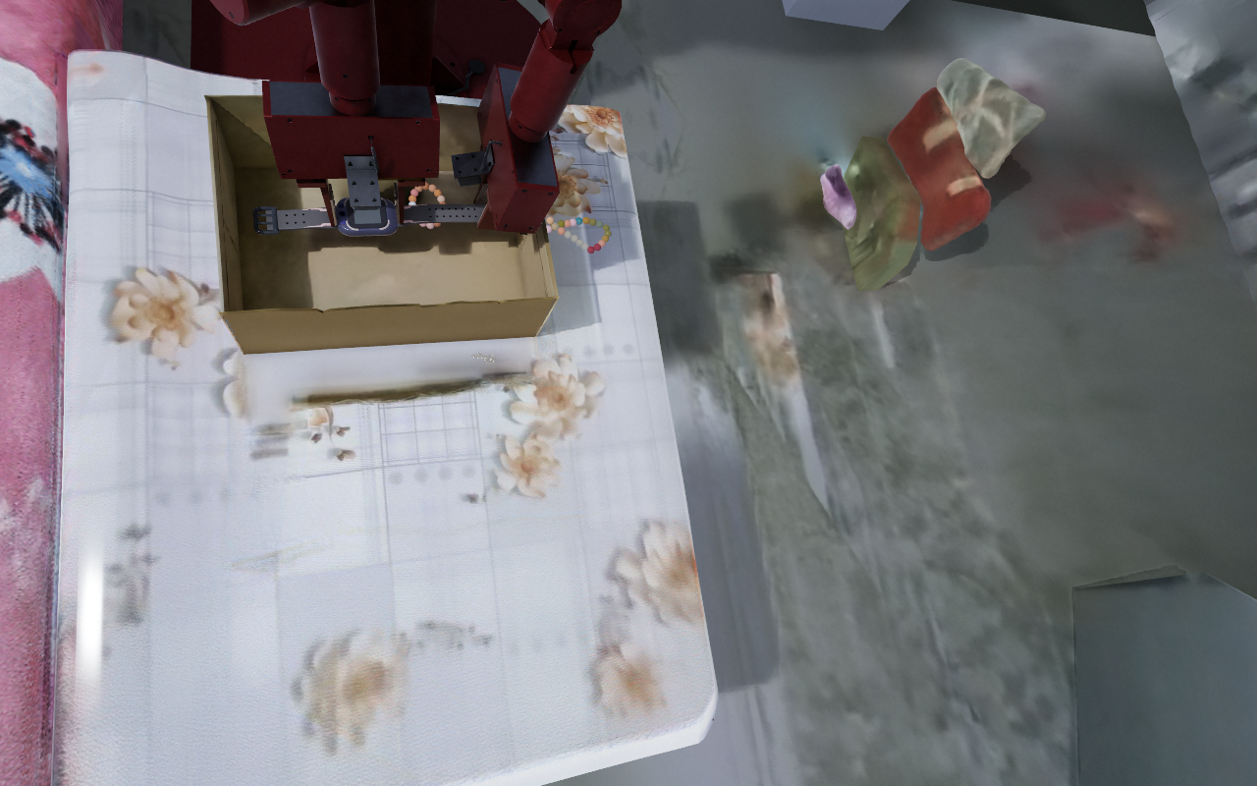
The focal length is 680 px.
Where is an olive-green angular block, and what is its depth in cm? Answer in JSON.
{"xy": [891, 191], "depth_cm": 151.8}
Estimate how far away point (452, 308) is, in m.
0.69
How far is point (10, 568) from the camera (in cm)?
58.8
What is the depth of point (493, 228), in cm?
77.1
